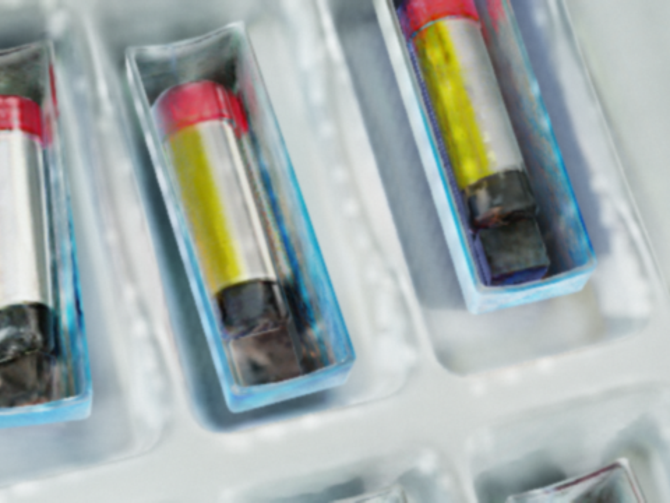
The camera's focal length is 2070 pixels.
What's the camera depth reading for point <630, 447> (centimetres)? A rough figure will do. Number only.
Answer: 43
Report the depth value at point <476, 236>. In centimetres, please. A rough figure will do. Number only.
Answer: 43
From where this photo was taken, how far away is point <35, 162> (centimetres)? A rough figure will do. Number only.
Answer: 43
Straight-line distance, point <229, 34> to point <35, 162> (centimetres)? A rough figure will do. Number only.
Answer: 5
